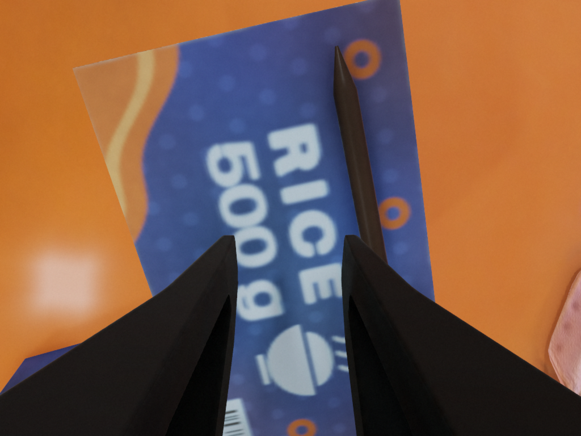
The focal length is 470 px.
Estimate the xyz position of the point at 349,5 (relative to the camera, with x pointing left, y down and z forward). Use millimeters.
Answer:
(-19, -67, 146)

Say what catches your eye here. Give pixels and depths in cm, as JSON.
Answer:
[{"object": "black pen", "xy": [371, 231], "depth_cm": 16.4}]

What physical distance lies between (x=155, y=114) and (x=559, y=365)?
357 millimetres

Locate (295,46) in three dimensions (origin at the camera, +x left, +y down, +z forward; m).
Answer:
(-0.002, -0.055, 0.149)

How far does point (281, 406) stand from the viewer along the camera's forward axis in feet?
0.65

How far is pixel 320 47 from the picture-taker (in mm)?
150

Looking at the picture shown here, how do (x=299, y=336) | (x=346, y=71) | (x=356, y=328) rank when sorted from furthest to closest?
(x=299, y=336) > (x=346, y=71) > (x=356, y=328)

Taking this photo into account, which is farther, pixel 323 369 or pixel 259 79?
pixel 323 369

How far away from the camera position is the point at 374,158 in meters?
0.16

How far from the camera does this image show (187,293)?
7.7 centimetres

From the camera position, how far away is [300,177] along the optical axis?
16.4cm

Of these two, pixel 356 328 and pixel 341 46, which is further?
pixel 341 46

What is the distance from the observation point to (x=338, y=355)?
0.19m

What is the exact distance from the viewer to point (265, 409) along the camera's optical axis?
19.7 cm

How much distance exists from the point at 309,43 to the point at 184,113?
0.153 ft

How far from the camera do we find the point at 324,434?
0.20m

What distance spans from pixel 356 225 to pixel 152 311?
0.11 meters

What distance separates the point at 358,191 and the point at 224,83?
2.25 inches
